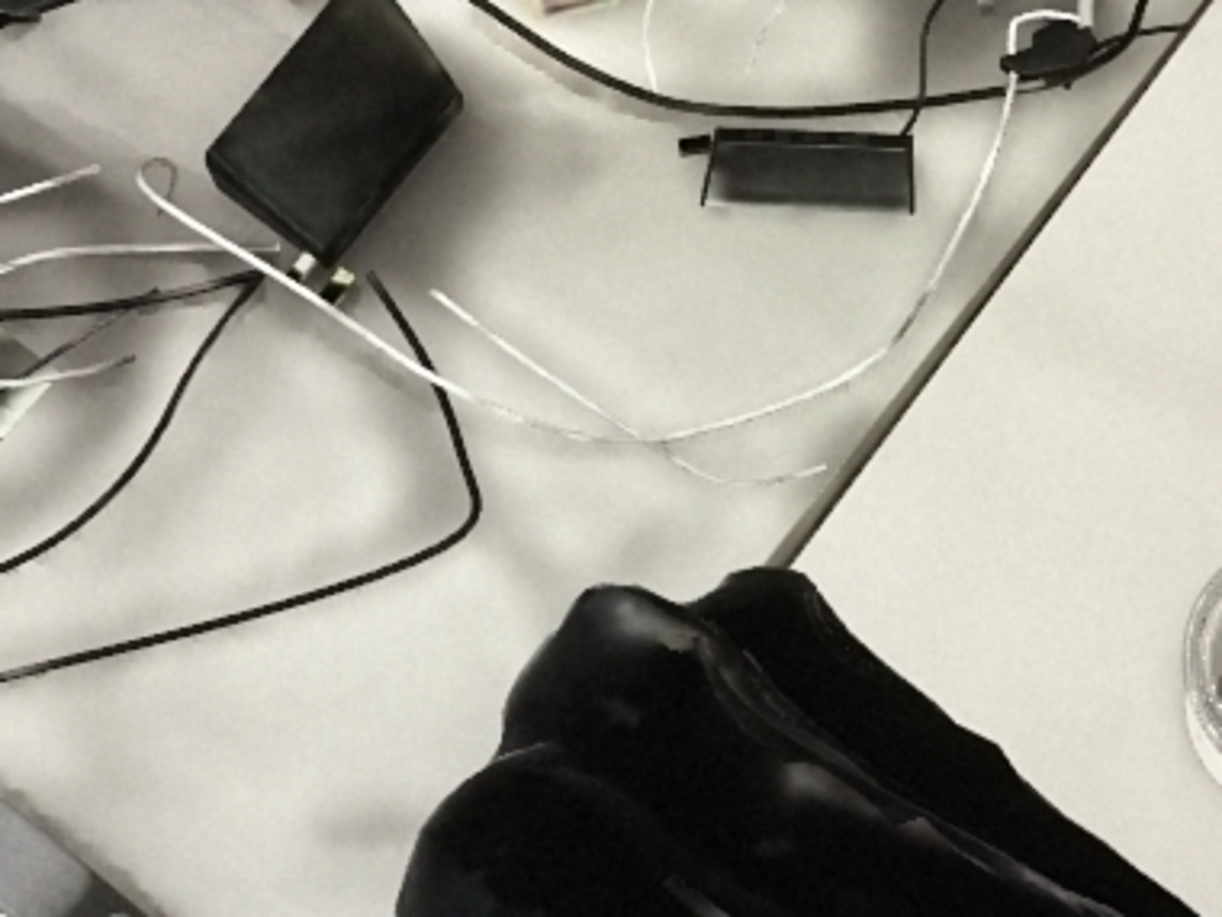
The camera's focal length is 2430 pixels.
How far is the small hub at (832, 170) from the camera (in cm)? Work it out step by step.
Real span ≈ 10.3 cm
Opposite edges: (707, 166), (913, 174)
Apparent span = √((913 - 707)² + (174 - 166)²) = 206 px
Distance from the camera = focal length · real span / apparent span = 2430 · 10.3 / 206 = 121.5 cm
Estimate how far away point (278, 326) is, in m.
1.21
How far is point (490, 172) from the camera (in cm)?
125.1
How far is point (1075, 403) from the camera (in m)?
1.19
